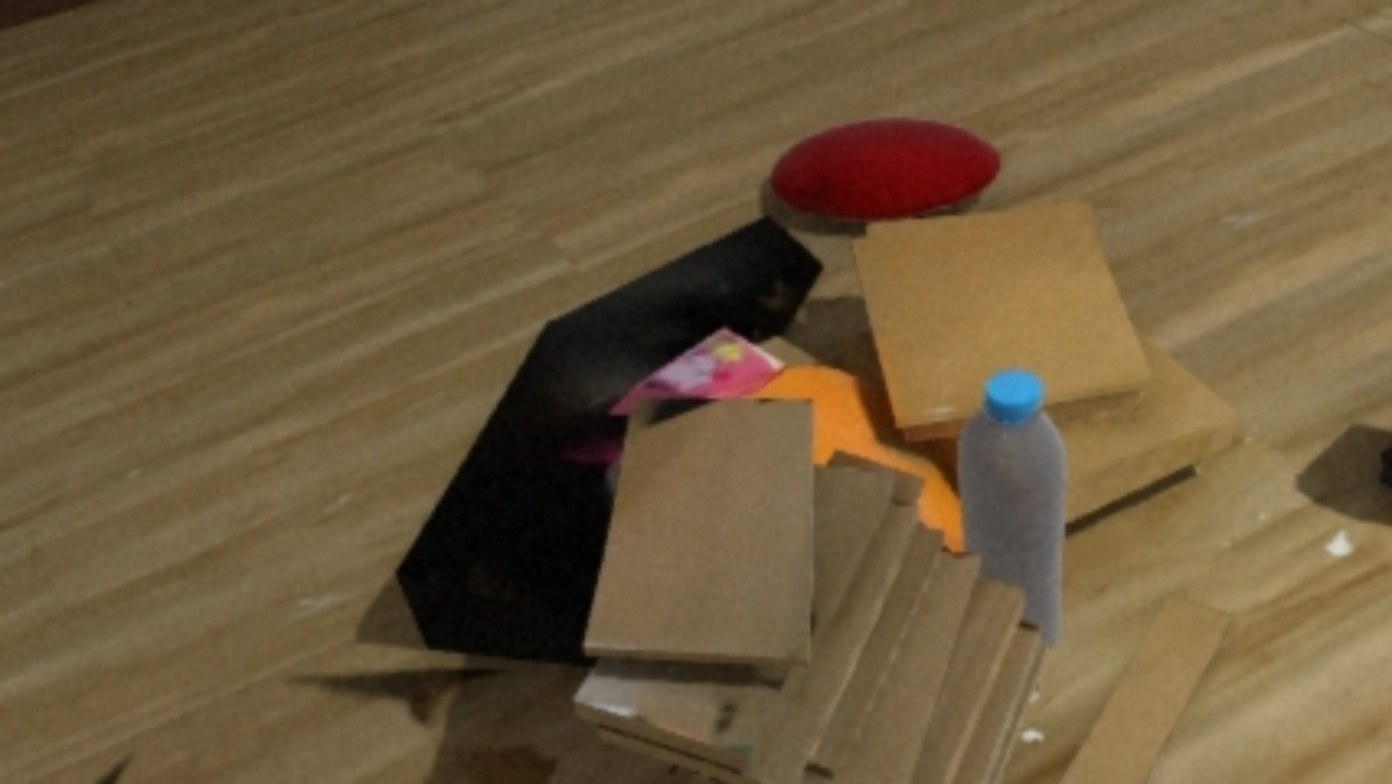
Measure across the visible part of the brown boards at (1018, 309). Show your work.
True size ≈ 18.1 cm
Edges: (872, 334), (1116, 293)
Size in the image = √((1116 - 872)² + (334 - 293)²) = 247 px
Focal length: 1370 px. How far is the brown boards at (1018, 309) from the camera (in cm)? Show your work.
Depth = focal length × true size / size in the image = 1370 × 18.1 / 247 = 100.4 cm
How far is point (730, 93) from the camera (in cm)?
155.5
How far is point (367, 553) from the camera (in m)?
1.10
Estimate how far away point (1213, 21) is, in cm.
148.3
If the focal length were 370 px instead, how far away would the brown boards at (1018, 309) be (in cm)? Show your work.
Depth = focal length × true size / size in the image = 370 × 18.1 / 247 = 27.1 cm
